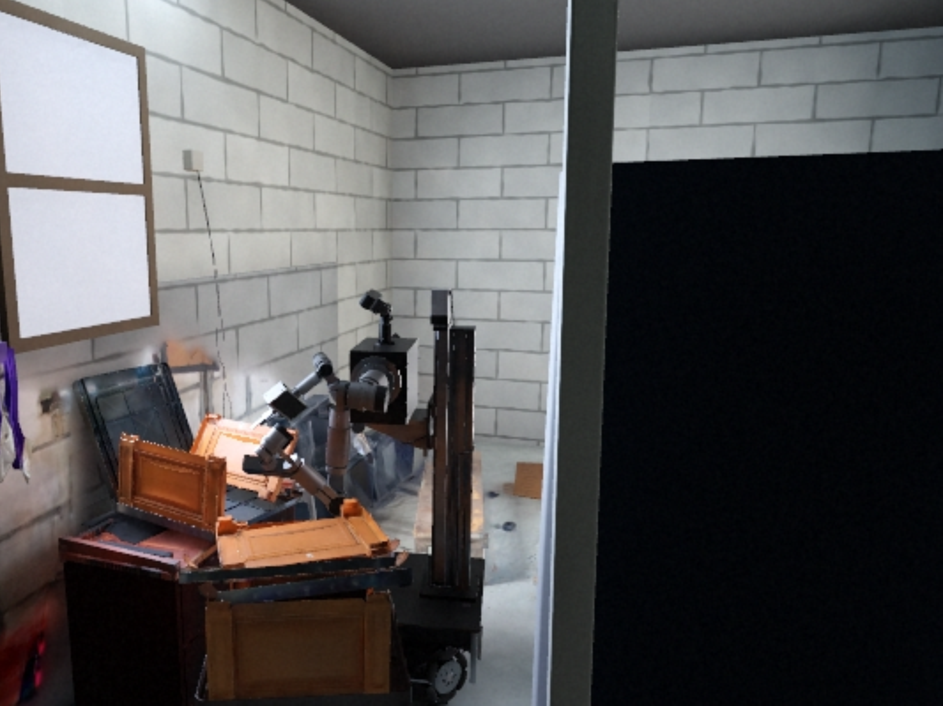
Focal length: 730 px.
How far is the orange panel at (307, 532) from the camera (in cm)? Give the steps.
Actual size ≈ 39.6 cm
Opposite edges: (217, 543), (376, 525)
Size in pixels = √((376 − 217)² + (543 − 525)²) = 160 px
Distance = focal length × actual size / size in pixels = 730 × 39.6 / 160 = 180.7 cm
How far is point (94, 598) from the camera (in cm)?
206.9
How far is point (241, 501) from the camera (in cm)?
241.2
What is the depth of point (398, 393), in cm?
224.3
